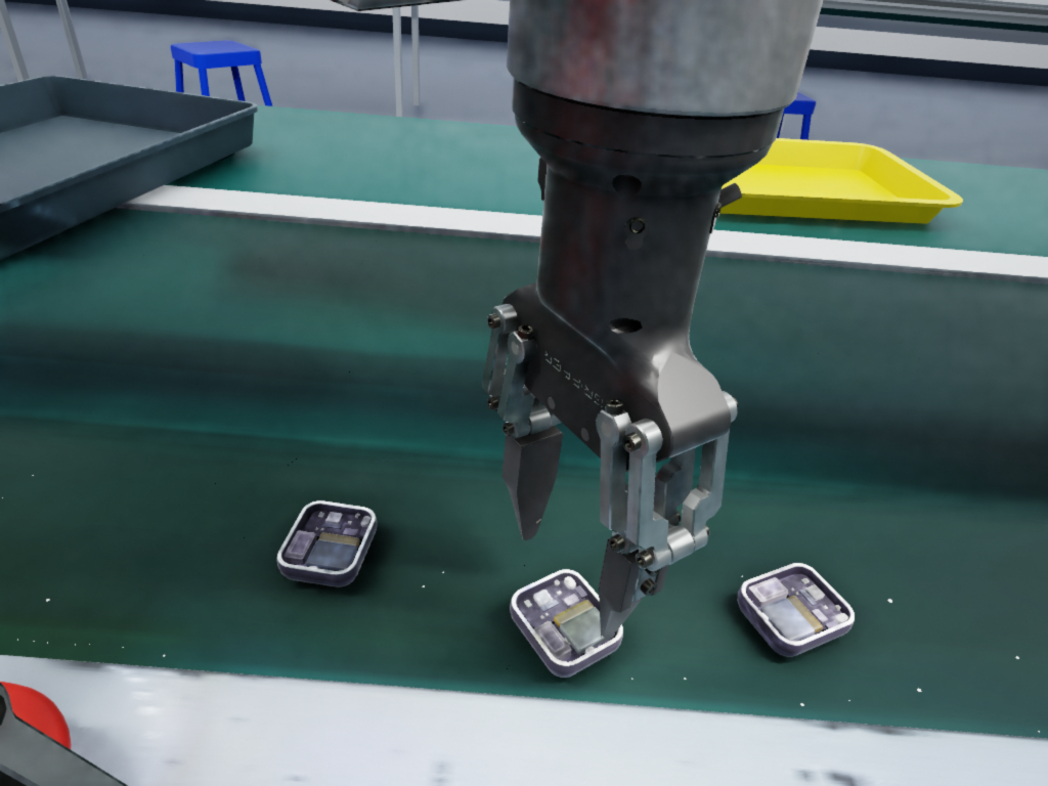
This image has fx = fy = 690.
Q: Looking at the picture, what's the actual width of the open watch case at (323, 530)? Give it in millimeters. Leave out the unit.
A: 39
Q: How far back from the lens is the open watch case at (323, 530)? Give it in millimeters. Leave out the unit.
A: 340
